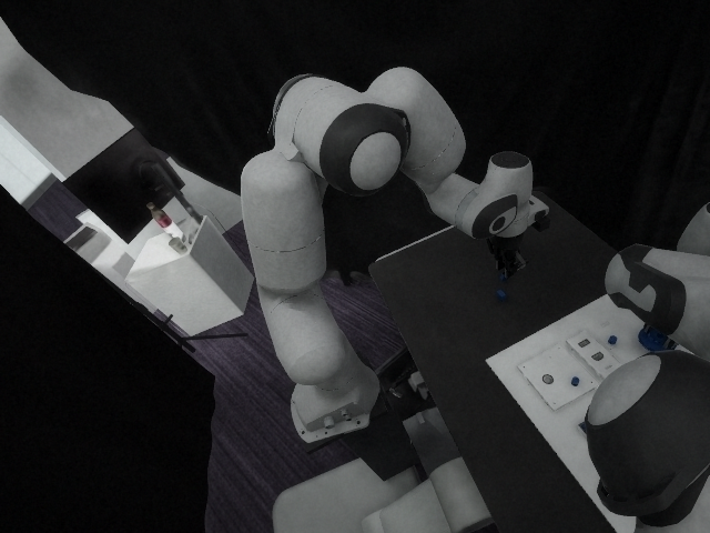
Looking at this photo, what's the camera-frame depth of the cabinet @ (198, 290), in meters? 1.975 m
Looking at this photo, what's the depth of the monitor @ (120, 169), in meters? 1.651 m
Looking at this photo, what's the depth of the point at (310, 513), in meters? 1.227 m
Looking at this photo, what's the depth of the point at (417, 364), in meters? 0.904 m
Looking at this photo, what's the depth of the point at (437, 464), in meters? 1.283 m
